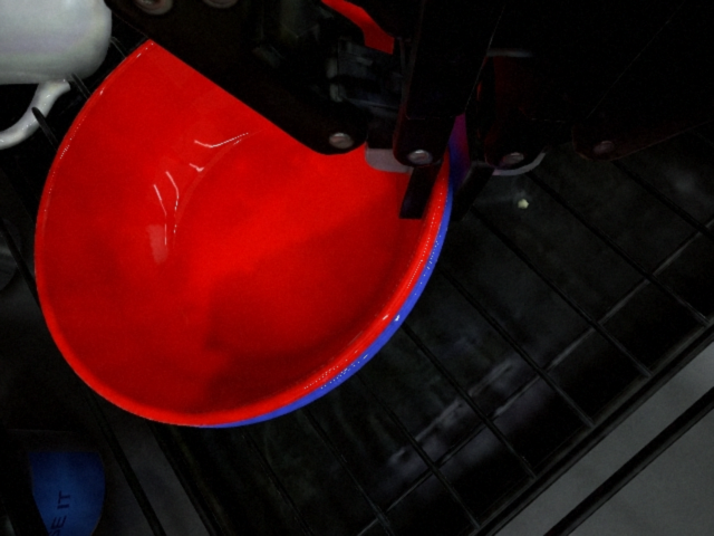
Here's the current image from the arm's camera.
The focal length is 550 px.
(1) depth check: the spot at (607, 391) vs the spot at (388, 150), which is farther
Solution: The spot at (607, 391).
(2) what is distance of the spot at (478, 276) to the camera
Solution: Approx. 24.8 centimetres.
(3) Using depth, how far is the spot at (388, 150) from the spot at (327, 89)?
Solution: Approx. 2.7 centimetres.
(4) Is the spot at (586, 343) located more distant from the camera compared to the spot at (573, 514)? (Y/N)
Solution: Y.
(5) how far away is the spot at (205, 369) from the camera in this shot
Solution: Approx. 18.6 centimetres.
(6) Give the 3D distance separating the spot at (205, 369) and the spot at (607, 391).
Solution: Approx. 14.8 centimetres.
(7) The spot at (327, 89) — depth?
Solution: Approx. 11.0 centimetres.
